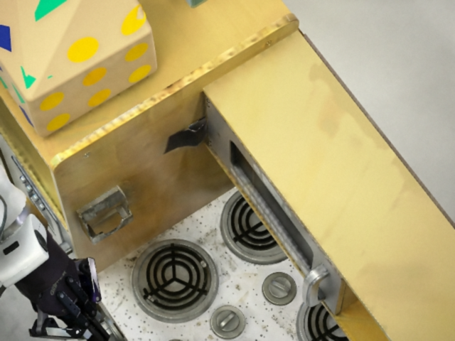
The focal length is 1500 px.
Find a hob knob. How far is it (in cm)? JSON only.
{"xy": [282, 290], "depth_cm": 229.8}
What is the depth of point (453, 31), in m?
3.12
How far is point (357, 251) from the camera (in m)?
1.89
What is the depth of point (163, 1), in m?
2.00
